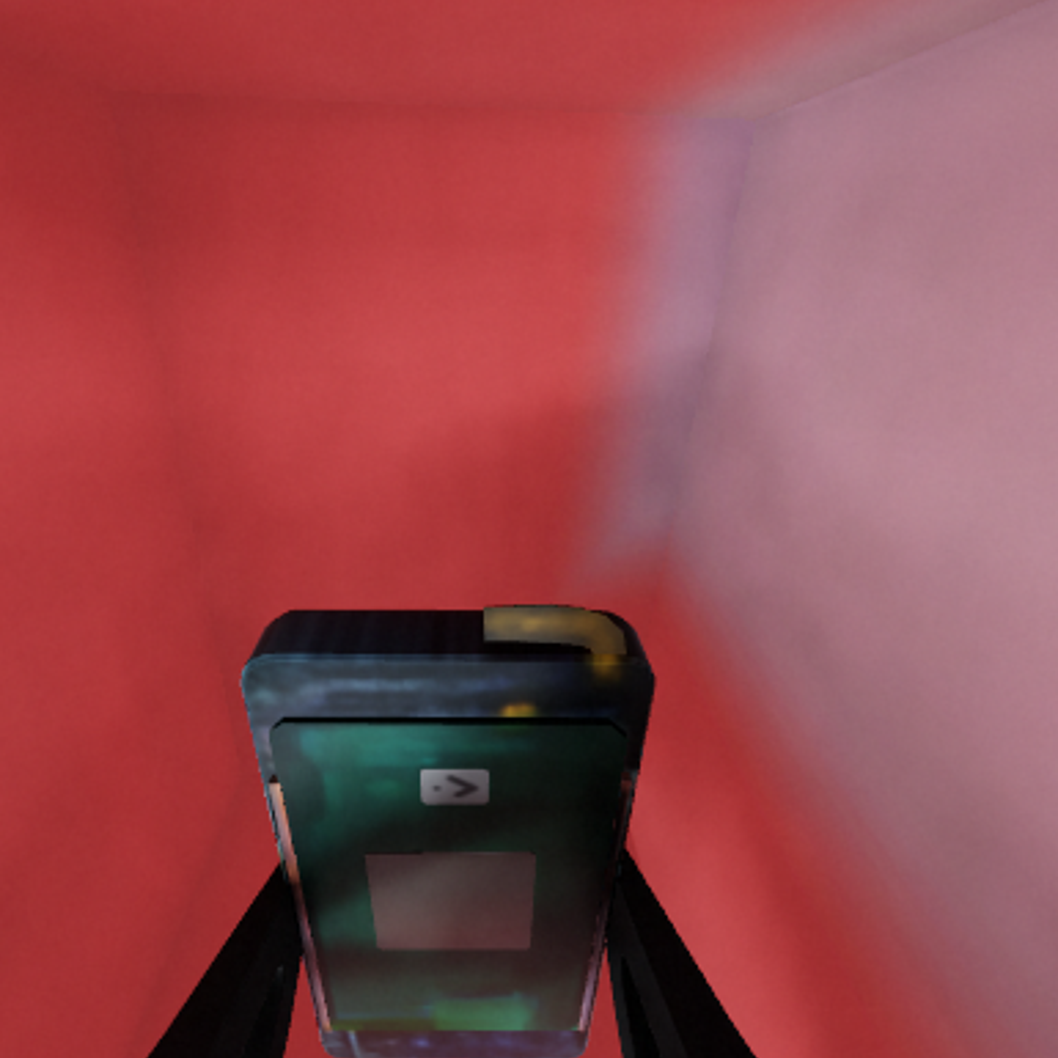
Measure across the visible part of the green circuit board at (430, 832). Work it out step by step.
Real size ≈ 5.3 cm
Endpoints: (274, 832), (628, 832)
Size in the image = 628 - 274 = 354 px
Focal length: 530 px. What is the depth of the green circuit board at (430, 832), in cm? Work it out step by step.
Depth = focal length * real size / size in the image = 530 * 5.3 / 354 = 7.9 cm
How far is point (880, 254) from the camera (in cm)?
7.7
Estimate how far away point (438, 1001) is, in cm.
10.0
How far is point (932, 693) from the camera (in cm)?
6.7
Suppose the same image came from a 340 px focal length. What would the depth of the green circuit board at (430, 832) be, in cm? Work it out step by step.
Depth = focal length * real size / size in the image = 340 * 5.3 / 354 = 5.1 cm
